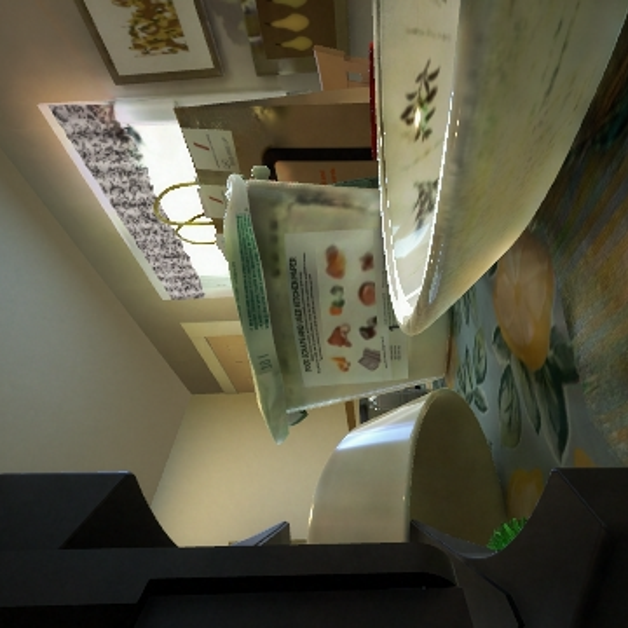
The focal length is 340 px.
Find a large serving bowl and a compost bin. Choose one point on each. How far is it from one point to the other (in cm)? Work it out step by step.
Large serving bowl: at (534, 79), depth: about 6.4 cm
Compost bin: at (314, 314), depth: about 33.2 cm
Offset in the image plane: about 9.3 cm
Depth offset = 33.2 - 6.4 = 26.8 cm
Total distance = sqrt(offset in the image plane^2 + depth offset^2) = sqrt(9.3^2 + 26.8^2) = 28.4 cm
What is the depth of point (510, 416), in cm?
21.5
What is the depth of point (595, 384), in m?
0.13
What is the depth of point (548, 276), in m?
0.16
